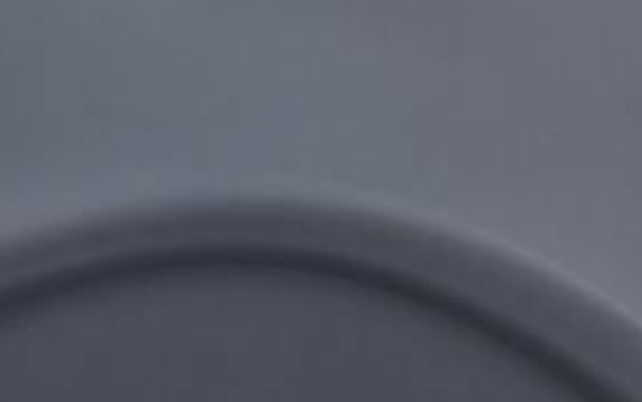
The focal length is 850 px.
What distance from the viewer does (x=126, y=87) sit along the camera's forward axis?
0.129 meters

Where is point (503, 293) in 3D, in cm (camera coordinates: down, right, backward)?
(1.7, 3.3, -16.7)

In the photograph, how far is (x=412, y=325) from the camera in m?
0.168

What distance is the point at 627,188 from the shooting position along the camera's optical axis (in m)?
0.104

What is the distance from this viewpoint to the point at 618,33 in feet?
0.316

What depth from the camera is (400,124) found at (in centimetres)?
12.4

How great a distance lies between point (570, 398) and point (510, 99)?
69 mm

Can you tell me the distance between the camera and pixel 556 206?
0.382 feet

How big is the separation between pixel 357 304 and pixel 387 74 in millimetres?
64

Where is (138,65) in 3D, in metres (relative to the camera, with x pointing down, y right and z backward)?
(-0.021, -0.028, -0.127)

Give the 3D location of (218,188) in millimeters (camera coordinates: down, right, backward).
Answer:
(-2, -19, -158)

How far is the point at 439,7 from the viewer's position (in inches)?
4.35

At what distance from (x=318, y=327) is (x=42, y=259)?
0.179ft

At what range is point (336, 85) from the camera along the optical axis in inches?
4.90

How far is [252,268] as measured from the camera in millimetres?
176
